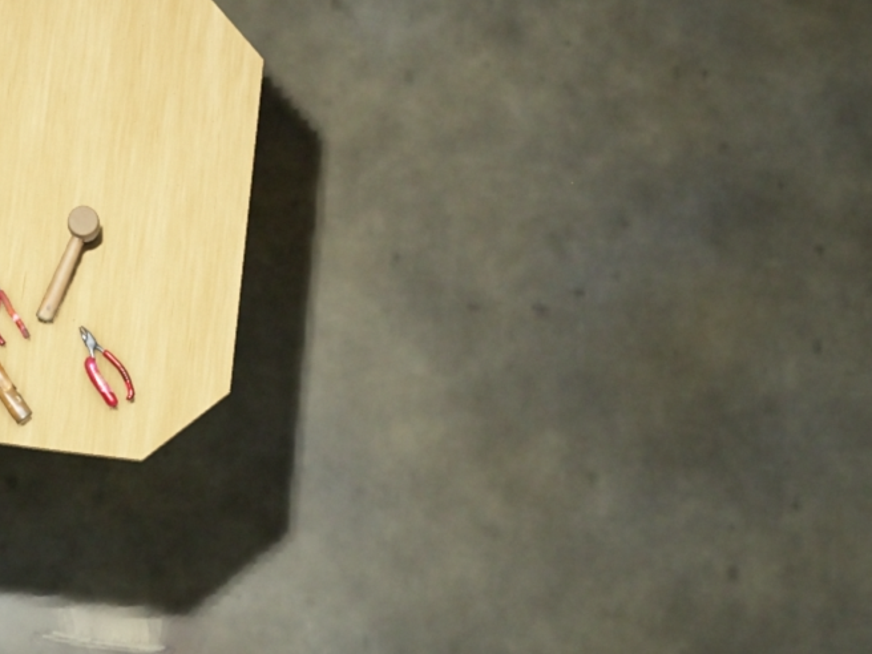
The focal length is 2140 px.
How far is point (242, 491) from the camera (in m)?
4.511
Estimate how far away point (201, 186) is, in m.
3.886
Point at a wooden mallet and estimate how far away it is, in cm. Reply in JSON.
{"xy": [77, 226], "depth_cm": 375.9}
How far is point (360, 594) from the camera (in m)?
4.464
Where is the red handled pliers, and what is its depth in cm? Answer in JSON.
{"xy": [92, 367], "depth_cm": 374.2}
